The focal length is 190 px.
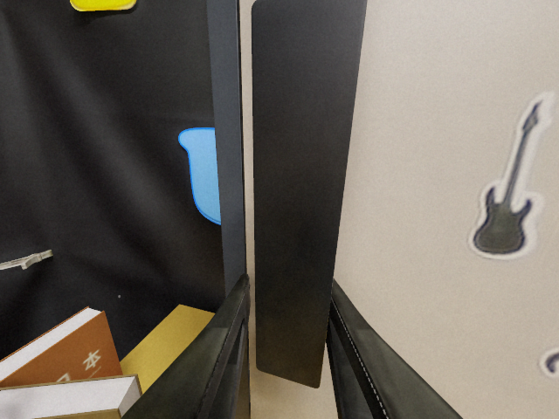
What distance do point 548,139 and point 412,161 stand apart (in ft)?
0.141

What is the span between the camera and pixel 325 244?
6.3 cm

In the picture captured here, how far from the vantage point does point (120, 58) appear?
1.634ft

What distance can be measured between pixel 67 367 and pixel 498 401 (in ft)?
1.720

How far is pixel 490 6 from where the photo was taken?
6.3 cm

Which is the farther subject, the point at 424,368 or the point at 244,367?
the point at 244,367

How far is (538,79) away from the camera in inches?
2.54

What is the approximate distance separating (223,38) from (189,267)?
77.9 cm

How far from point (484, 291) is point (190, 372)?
12.5 cm

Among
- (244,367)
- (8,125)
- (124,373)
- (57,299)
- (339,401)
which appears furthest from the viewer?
(57,299)

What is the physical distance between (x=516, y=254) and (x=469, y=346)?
0.053m

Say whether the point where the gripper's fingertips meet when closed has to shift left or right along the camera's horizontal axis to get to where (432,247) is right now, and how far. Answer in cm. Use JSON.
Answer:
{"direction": "right", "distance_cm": 6.9}

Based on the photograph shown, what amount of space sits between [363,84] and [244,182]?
70mm

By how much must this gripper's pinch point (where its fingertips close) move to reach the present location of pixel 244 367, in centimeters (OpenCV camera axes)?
(-3.0, 8.5, 4.5)

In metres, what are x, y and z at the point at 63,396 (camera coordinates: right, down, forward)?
(-0.263, 0.228, 0.226)

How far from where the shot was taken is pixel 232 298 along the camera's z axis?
3.05 inches

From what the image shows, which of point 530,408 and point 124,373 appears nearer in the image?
point 530,408

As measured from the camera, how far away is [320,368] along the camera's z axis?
0.257 ft

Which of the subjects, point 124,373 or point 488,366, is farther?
point 124,373

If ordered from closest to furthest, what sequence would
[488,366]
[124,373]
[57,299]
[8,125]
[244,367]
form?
1. [488,366]
2. [244,367]
3. [124,373]
4. [8,125]
5. [57,299]

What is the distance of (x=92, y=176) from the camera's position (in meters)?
0.594

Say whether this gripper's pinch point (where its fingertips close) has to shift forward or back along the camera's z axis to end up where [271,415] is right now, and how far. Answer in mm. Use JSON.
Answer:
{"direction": "forward", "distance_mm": 52}

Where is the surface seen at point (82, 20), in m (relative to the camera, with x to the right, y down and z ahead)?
(-0.518, -0.497, 0.488)

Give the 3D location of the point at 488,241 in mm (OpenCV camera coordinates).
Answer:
(91, 14, 81)

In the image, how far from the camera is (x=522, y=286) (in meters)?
0.082

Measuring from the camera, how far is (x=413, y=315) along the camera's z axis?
3.87 inches

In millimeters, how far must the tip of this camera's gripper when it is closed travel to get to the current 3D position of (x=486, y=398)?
126
